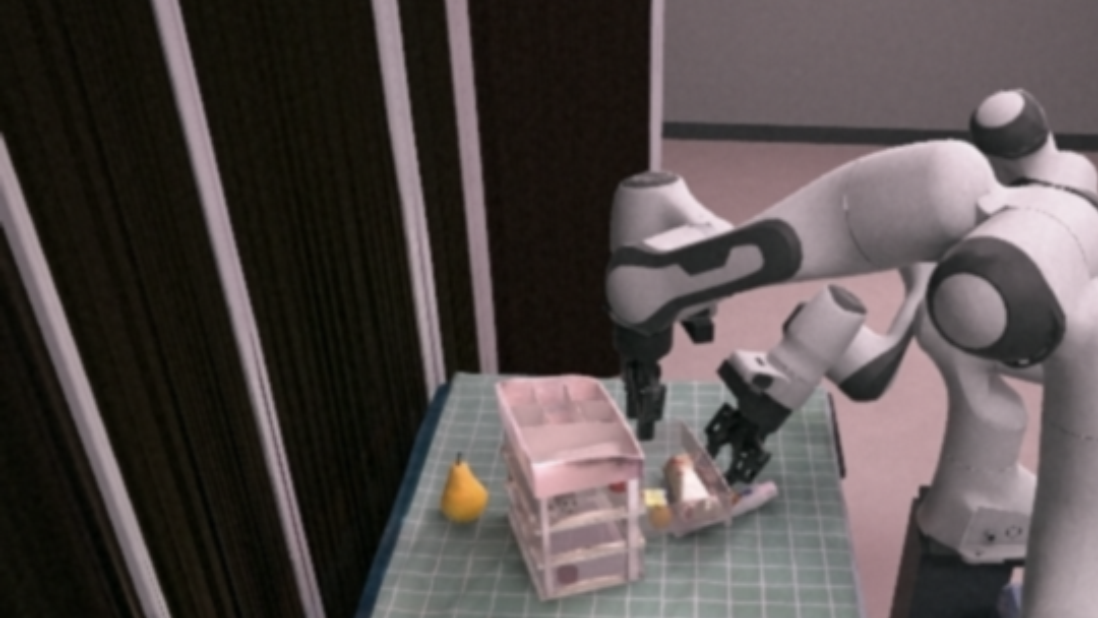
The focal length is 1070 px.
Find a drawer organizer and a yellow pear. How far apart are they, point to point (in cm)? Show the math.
Drawer organizer: at (556, 452), depth ≈ 149.3 cm
Yellow pear: at (454, 501), depth ≈ 163.0 cm
Offset in the image plane ≈ 18.1 cm
Depth offset = 163.0 - 149.3 = 13.7 cm
Distance = sqrt(offset in the image plane^2 + depth offset^2) = sqrt(18.1^2 + 13.7^2) = 22.7 cm
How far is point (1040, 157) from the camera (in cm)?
153.0
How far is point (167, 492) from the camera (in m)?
1.160
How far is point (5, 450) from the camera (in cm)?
89.5
